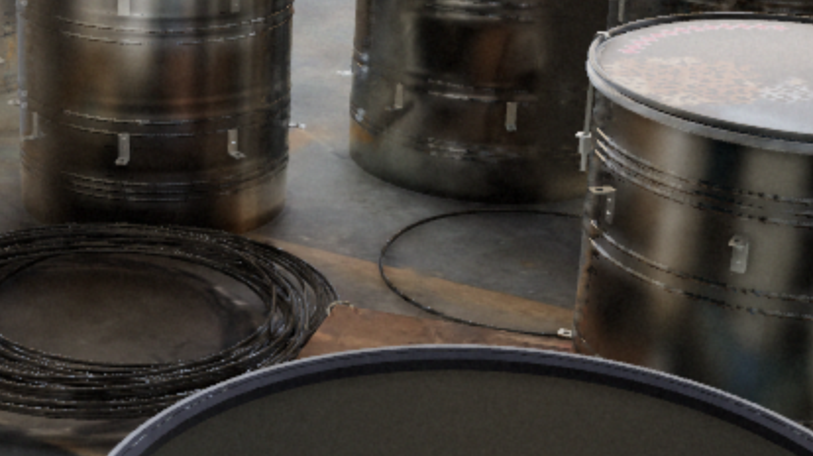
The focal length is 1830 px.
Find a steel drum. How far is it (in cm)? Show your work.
Position in the image: (116, 54)
Opposite edges: (17, 45), (292, 45)
Size in pixels = 292 - 17 = 275 px
Real size ≈ 37.2 cm
Distance = focal length × real size / size in pixels = 1830 × 37.2 / 275 = 247.5 cm
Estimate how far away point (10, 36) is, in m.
2.851
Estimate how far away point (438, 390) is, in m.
1.157
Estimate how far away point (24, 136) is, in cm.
250.4
